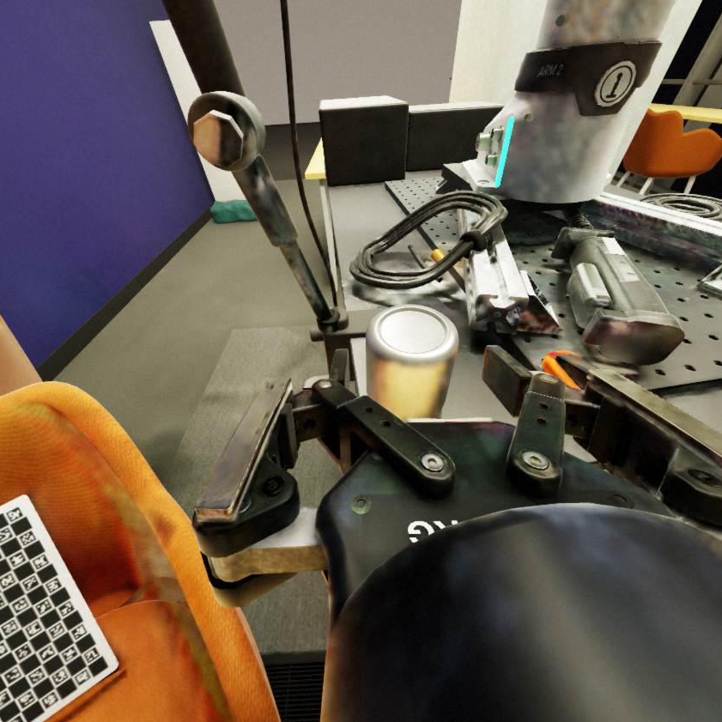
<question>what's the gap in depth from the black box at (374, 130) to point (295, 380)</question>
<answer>From the camera, point (295, 380) is more distant than the black box at (374, 130) by 86.5 centimeters.</answer>
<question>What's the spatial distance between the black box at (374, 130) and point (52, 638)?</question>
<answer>The estimated distance from point (52, 638) to the black box at (374, 130) is 102.4 centimeters.</answer>
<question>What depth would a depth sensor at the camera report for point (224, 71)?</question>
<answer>From the lens, point (224, 71) is about 13.7 centimeters away.</answer>
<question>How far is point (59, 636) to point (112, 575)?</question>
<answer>From point (59, 636) to point (112, 575) it is 8.8 centimeters.</answer>
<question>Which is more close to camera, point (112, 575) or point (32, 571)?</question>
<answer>Comparing point (112, 575) and point (32, 571), the smaller distance from the camera belongs to point (32, 571).</answer>
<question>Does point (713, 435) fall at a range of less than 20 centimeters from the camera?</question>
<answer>yes</answer>
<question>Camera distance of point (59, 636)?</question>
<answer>In camera coordinates, point (59, 636) has a depth of 46.4 centimeters.</answer>
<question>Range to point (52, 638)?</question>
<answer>The distance from the camera to point (52, 638) is 46.2 centimeters.</answer>
